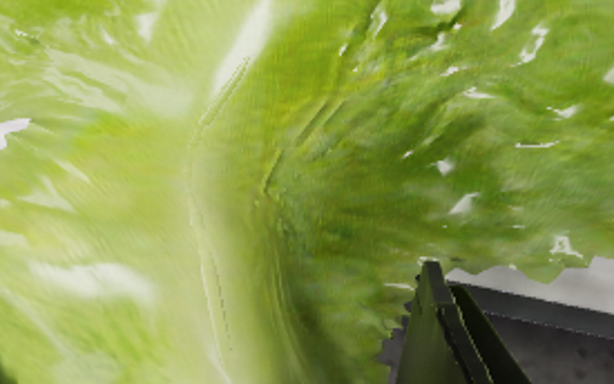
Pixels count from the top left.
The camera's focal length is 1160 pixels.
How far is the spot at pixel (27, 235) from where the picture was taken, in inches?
4.9 in
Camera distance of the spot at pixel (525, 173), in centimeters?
13.9 cm
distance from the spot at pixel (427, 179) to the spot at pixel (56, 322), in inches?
1.8 in
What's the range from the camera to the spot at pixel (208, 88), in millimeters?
129 mm
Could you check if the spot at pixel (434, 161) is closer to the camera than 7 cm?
no
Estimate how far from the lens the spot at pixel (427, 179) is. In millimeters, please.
140 mm
